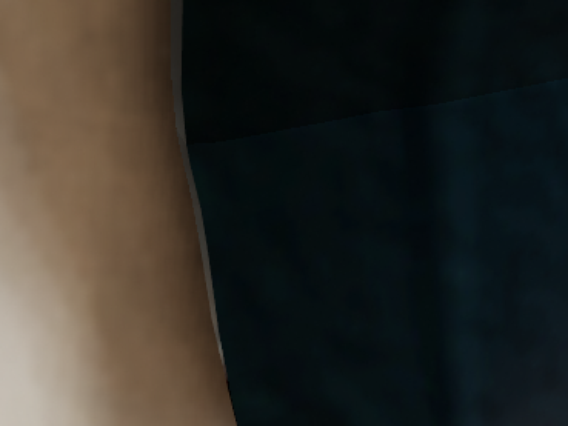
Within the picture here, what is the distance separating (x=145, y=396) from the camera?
0.10m

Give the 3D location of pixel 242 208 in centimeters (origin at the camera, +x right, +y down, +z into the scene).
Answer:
(-0.3, 0.0, 7.2)

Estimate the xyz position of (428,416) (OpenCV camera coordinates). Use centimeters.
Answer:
(1.2, 1.7, 8.2)

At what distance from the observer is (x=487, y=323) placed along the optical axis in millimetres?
84

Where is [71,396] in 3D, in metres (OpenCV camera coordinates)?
(-0.020, 0.017, 0.093)

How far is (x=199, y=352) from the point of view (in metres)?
0.10

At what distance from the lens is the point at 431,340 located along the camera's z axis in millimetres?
81

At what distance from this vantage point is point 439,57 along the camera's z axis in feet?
0.24

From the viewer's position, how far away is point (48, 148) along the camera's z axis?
83mm

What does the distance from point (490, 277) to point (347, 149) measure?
0.73 inches

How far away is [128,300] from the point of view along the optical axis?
0.09m

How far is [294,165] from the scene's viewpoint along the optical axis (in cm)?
7.2

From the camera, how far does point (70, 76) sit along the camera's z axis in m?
0.08
